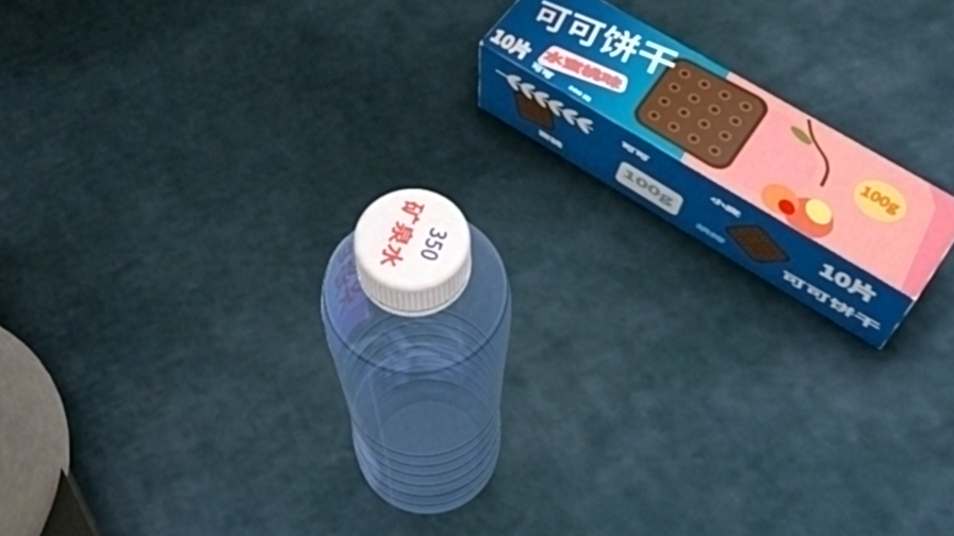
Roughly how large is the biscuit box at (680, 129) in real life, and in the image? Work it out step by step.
Physical size ≈ 20.5 cm
Edges: (500, 20), (929, 280)
Size in pixels = √((929 − 500)² + (280 − 20)²) = 502 px
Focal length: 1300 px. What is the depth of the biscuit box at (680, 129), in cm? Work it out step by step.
Distance = focal length × physical size / size in pixels = 1300 × 20.5 / 502 = 53.1 cm
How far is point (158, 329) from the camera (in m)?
0.551
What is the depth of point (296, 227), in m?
0.572
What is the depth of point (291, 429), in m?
0.530
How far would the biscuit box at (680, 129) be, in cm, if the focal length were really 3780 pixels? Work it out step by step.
Distance = focal length × physical size / size in pixels = 3780 × 20.5 / 502 = 154.4 cm
